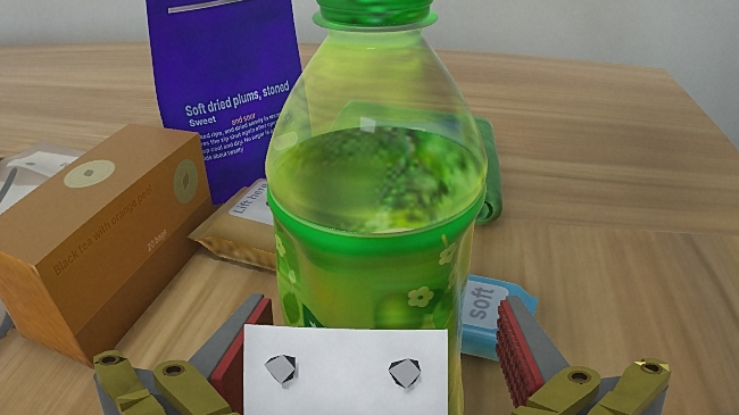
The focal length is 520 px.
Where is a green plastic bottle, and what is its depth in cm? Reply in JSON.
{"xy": [401, 226], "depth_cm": 12.2}
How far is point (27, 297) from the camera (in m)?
0.205
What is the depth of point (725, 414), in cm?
20.5
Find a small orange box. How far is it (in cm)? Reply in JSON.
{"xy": [72, 270], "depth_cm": 21.1}
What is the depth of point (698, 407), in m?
0.212
